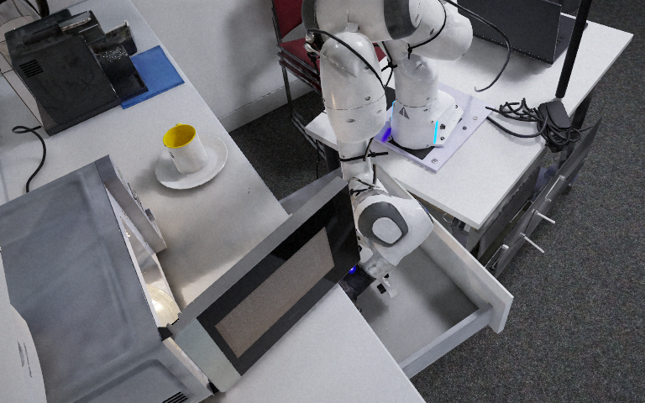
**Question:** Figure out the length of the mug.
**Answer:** 0.12 metres or so.

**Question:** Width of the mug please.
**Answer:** I'd put it at 0.08 metres.

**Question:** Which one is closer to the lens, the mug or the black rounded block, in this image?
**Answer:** the mug

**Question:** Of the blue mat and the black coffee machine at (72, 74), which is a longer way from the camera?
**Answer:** I think the blue mat.

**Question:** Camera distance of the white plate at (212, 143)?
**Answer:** I'd estimate 1.30 metres.

